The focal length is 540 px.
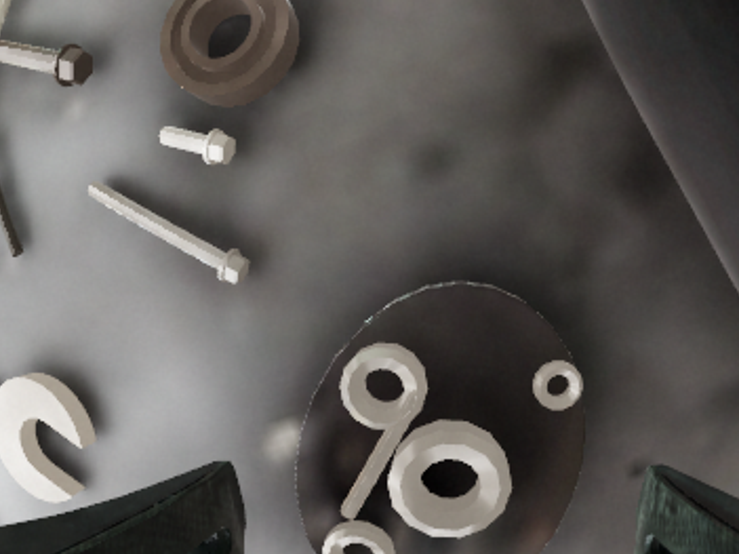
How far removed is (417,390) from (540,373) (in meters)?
0.022

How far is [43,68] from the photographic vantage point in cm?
10.9

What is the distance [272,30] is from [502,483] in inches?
3.78

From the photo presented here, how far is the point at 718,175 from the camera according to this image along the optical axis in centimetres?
6.4

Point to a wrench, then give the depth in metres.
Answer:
(34, 401), 0.113 metres

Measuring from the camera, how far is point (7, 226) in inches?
4.54

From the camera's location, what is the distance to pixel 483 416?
9.6 cm

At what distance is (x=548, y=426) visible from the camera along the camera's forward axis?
0.095 metres

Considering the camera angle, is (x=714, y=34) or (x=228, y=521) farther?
(x=228, y=521)

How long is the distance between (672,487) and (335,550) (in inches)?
2.48

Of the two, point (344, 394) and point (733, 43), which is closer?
point (733, 43)

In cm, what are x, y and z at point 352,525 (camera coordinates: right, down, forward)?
(-0.4, 4.8, 9.8)

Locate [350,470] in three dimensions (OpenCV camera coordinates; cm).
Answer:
(-0.4, 3.7, 10.0)

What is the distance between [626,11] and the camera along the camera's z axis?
6.5cm

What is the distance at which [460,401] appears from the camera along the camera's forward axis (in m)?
0.096

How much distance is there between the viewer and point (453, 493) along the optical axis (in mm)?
98

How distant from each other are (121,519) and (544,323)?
7.5 cm
